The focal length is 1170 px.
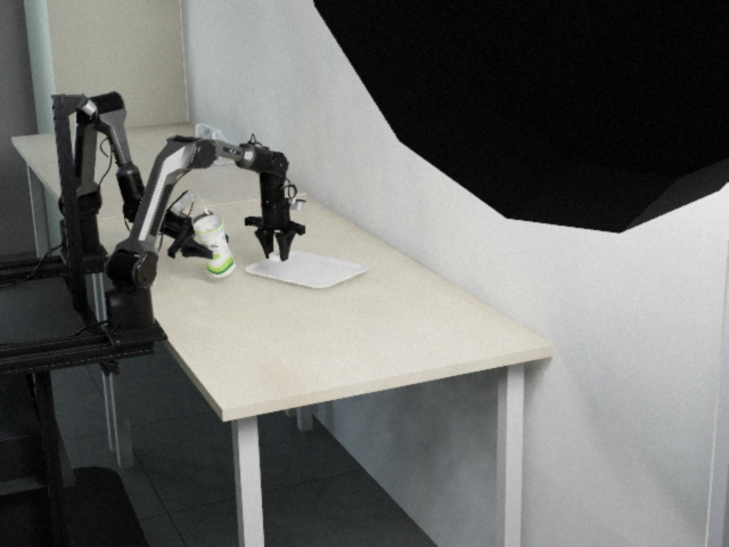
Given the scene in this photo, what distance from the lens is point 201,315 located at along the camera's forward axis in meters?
2.60

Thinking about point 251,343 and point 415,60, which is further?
point 251,343

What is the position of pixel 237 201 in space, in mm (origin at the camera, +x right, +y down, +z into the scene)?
(-382, -218, 3529)

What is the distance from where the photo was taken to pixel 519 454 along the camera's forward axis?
2.48m

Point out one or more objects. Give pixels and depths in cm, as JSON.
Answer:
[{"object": "clear bottle", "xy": [214, 235], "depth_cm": 270.0}, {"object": "white tray", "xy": [300, 270], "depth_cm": 287.3}]

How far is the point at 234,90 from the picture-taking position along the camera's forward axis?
4.15 meters

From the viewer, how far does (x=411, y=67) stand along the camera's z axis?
1.19m

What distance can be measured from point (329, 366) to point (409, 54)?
1190mm

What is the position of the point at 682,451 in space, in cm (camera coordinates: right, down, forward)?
(55.1, 30.9, 203.2)

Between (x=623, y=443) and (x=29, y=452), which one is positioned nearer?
(x=623, y=443)

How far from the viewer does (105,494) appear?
9.764 feet

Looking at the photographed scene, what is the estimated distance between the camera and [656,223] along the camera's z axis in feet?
6.58

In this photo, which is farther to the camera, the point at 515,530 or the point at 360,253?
the point at 360,253

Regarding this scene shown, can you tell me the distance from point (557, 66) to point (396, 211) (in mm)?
1860

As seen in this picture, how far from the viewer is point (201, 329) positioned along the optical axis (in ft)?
8.23

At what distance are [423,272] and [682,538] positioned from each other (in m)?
1.00

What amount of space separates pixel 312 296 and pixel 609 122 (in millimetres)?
1569

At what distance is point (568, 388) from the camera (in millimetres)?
2350
